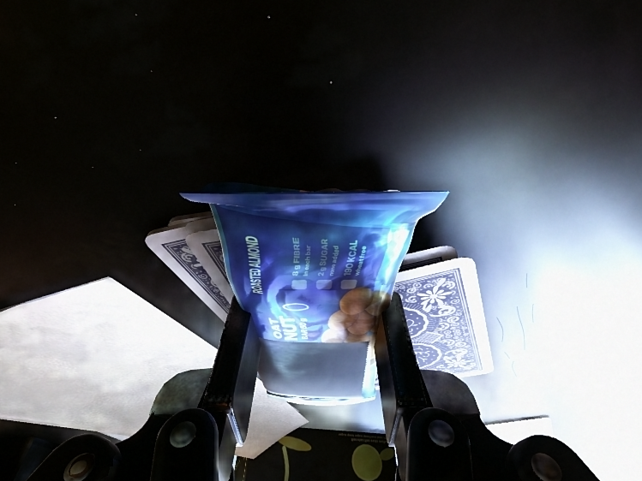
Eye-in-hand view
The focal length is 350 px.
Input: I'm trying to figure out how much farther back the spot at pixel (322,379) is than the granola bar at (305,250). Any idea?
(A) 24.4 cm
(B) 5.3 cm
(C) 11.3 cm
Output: B
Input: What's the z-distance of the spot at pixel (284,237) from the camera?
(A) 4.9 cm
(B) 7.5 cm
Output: B
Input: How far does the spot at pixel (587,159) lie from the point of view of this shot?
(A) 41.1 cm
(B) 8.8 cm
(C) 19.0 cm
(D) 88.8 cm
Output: B
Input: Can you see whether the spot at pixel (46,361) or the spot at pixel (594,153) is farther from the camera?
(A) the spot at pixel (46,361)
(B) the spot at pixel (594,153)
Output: A
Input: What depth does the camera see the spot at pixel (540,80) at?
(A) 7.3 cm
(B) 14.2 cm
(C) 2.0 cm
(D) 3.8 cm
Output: A
